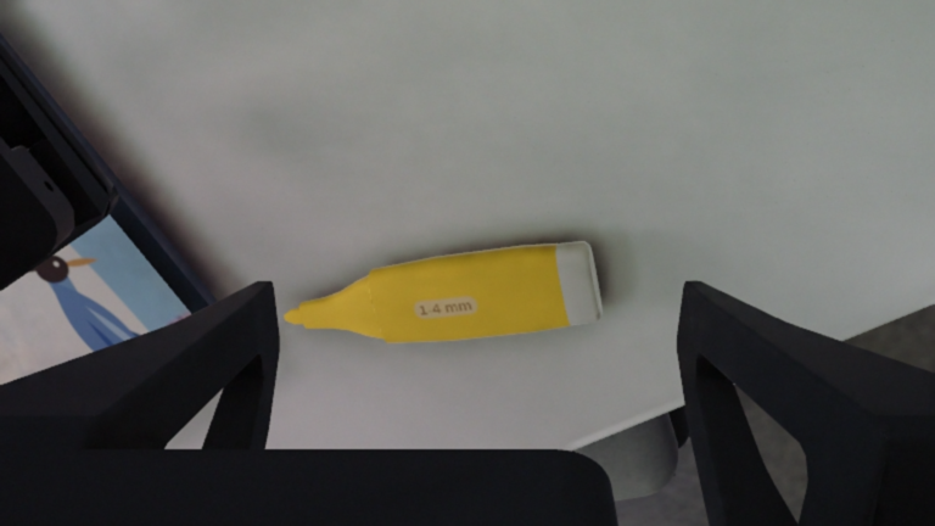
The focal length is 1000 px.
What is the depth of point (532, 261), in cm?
29.5
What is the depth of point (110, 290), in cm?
32.1
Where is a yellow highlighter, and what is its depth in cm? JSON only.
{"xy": [460, 308], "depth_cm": 30.4}
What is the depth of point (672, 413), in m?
1.01
